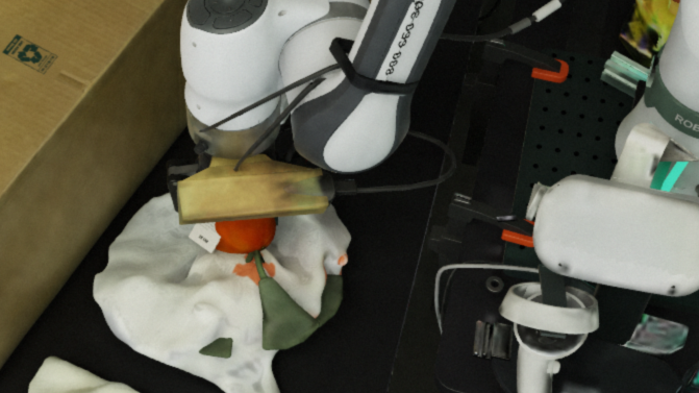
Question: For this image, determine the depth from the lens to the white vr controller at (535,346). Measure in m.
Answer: 1.36

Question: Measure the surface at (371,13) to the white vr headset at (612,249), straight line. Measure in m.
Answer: 0.33

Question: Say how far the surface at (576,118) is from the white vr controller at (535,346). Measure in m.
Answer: 0.35

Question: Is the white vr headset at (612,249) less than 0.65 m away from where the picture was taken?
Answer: No

